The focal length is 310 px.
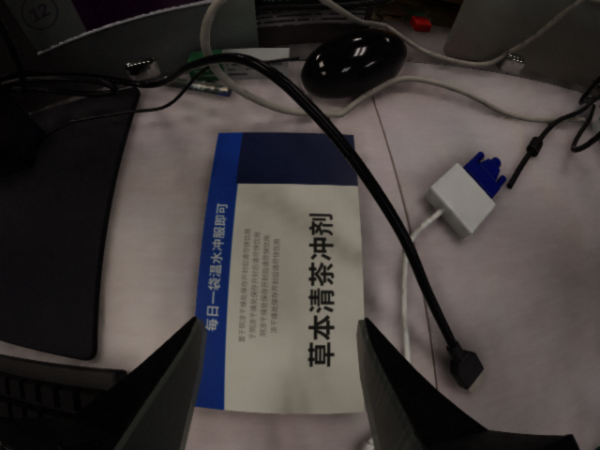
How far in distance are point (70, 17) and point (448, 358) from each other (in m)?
0.399

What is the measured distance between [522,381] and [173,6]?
1.323ft

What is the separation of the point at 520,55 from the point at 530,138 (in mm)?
119

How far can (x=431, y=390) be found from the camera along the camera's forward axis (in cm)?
6.7

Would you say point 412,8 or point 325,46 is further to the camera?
point 412,8

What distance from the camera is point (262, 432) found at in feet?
0.528

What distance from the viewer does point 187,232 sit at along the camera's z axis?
0.206 metres

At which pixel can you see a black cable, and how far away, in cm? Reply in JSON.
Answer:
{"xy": [464, 363], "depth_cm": 16.2}

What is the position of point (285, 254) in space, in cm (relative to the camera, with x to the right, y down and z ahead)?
(-0.9, 1.7, 18.0)

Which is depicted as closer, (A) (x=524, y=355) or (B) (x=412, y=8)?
(A) (x=524, y=355)

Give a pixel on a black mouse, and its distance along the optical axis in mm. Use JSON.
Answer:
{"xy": [347, 57], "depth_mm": 220}

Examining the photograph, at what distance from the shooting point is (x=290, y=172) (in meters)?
0.200

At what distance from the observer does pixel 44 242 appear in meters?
0.192

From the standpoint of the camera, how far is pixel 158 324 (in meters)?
0.183

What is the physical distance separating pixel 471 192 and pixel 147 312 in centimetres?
24.7

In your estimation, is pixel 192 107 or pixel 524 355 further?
pixel 192 107

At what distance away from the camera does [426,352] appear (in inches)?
7.10

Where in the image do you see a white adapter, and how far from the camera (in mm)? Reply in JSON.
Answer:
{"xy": [471, 186], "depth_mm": 208}

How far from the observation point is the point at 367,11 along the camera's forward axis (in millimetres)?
247

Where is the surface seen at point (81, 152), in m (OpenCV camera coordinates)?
(-0.196, -0.065, 0.222)
